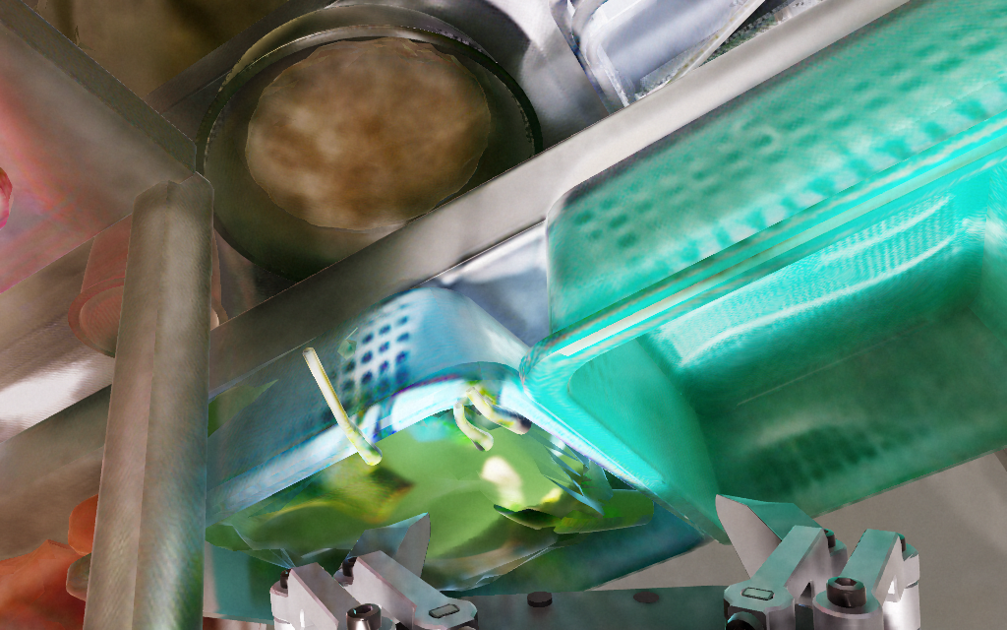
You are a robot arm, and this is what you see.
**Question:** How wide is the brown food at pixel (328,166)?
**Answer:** 20.6 cm

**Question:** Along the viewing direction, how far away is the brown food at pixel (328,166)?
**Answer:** 61.4 cm

